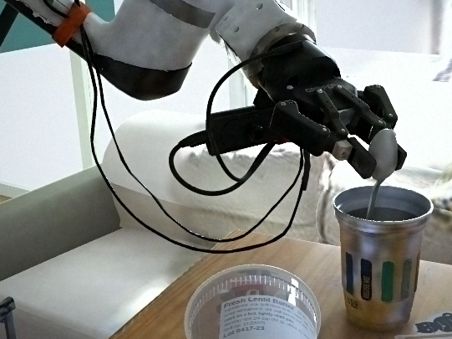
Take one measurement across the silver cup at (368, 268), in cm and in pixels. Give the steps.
Physical size ≈ 14.5 cm
Edge pixels: (357, 325), (386, 186)
Size in the image = √((386 − 357)² + (325 − 186)²) = 142 px
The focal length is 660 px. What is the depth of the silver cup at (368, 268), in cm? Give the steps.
Depth = focal length × physical size / size in the image = 660 × 14.5 / 142 = 67.4 cm
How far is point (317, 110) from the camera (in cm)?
64.2
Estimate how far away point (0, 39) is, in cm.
115.7
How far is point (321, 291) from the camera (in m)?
0.730
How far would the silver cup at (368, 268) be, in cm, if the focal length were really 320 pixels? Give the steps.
Depth = focal length × physical size / size in the image = 320 × 14.5 / 142 = 32.7 cm
